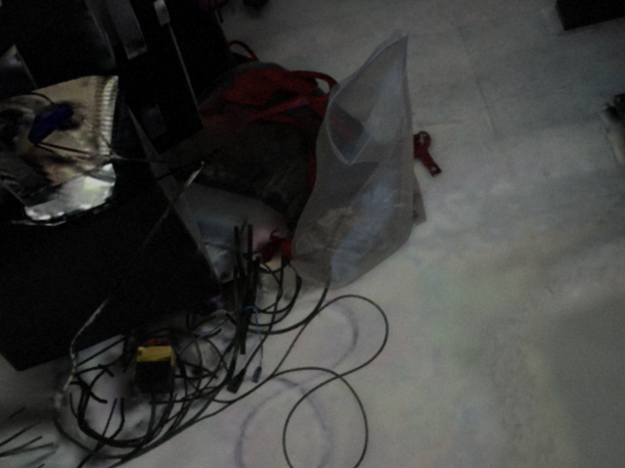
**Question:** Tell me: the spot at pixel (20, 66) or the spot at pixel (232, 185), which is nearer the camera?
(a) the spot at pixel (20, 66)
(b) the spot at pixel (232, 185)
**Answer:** a

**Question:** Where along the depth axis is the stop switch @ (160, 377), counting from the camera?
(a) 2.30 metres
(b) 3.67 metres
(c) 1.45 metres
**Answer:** a

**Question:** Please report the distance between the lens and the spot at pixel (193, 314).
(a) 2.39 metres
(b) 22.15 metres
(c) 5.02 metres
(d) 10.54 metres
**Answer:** a

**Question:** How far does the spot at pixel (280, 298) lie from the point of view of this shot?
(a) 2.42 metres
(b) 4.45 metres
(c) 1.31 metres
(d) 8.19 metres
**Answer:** a

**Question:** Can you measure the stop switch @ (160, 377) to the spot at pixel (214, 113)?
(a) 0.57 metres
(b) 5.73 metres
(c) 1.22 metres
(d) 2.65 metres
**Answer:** a

